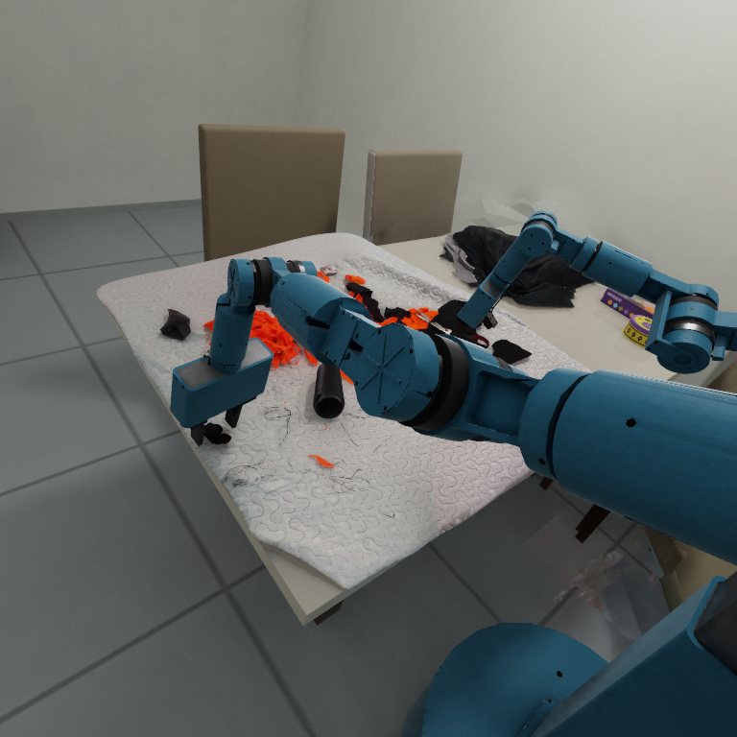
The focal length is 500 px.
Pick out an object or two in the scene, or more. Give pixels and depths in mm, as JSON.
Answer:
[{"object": "long black fabric strip", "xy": [372, 302], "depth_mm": 1142}, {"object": "black scrap", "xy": [181, 321], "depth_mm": 991}, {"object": "black thread cone", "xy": [331, 393], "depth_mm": 865}]

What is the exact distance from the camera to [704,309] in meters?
0.810

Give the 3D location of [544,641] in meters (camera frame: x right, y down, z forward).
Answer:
(0.409, 0.634, 1.151)

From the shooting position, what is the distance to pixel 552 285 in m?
1.565

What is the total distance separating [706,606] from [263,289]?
2.310 ft

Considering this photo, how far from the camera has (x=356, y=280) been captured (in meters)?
1.186

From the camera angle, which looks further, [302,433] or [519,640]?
[519,640]

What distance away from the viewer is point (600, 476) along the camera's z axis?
0.268 metres

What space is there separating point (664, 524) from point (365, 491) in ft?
1.887

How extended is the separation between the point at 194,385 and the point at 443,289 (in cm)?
78.9

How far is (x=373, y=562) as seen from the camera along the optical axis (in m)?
0.700

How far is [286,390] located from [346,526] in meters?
0.304

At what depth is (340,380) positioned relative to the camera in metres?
0.914

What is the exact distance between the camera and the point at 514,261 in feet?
3.204

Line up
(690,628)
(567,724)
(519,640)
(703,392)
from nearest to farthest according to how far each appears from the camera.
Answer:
1. (703,392)
2. (690,628)
3. (567,724)
4. (519,640)

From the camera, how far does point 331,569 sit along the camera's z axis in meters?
0.675

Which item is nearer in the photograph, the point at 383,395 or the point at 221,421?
the point at 383,395

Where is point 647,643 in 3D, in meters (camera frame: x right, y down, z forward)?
(0.413, 0.407, 0.734)
